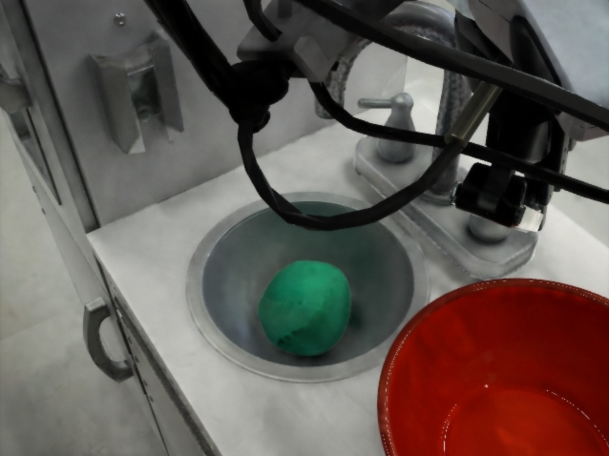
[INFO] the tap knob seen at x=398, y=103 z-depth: 0.494 m
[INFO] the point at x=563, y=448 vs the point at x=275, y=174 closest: the point at x=563, y=448
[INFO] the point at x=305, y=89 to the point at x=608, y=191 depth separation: 0.279 m
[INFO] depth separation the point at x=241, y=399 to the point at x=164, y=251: 0.079 m
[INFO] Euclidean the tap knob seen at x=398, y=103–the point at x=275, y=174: 0.112 m
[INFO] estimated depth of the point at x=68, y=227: 0.607 m
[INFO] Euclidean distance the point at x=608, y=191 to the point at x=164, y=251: 0.314 m
